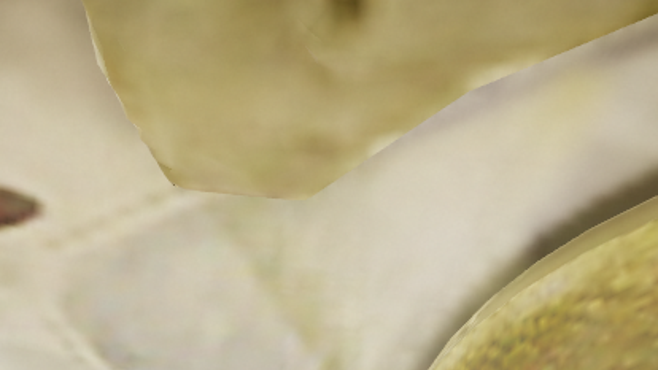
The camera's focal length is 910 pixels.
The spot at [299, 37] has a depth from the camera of 94 mm.
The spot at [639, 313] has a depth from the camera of 99 mm.
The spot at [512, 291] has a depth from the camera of 119 mm.
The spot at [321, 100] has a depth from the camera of 102 mm.
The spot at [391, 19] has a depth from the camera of 93 mm.
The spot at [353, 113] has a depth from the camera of 103 mm.
